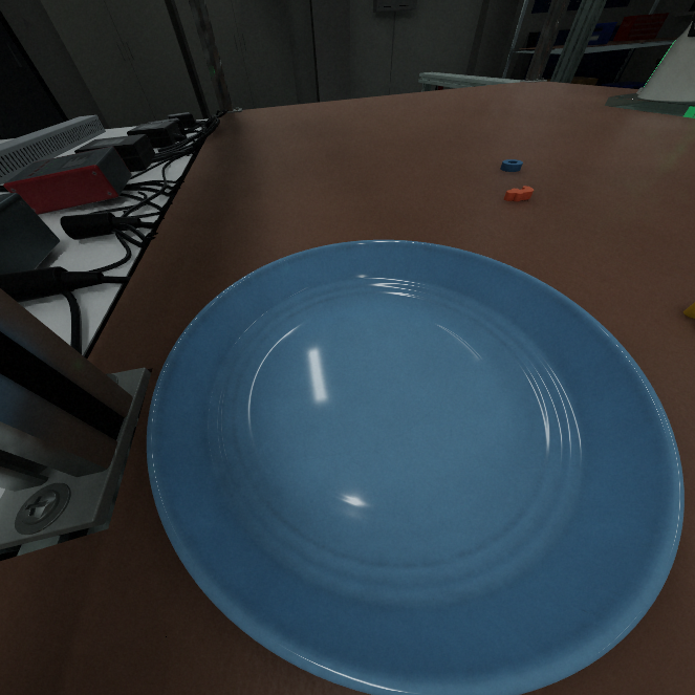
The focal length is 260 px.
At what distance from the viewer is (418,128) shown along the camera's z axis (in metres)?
0.587

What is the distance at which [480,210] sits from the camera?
0.958 ft

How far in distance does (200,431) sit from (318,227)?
23.2 centimetres

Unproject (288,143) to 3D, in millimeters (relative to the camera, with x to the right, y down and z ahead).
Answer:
(-123, -415, 546)

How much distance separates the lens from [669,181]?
12.87 inches

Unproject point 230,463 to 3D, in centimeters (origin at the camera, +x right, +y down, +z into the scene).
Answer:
(-5.1, 5.0, 10.8)

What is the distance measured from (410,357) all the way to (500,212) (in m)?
0.237

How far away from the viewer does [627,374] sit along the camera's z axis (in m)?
0.108

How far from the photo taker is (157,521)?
10.0cm

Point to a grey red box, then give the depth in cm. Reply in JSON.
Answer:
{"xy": [47, 194], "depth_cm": 34.7}

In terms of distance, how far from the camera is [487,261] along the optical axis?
0.538 feet

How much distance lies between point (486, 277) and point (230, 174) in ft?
1.424

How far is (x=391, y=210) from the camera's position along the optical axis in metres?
0.300

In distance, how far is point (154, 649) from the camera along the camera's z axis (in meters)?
0.076

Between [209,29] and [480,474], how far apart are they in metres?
1.236

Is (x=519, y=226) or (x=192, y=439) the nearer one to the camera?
(x=192, y=439)

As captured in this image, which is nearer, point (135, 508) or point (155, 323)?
point (135, 508)

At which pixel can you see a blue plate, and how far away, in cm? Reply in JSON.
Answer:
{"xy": [531, 536], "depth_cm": 9.0}

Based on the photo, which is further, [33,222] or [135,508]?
[33,222]
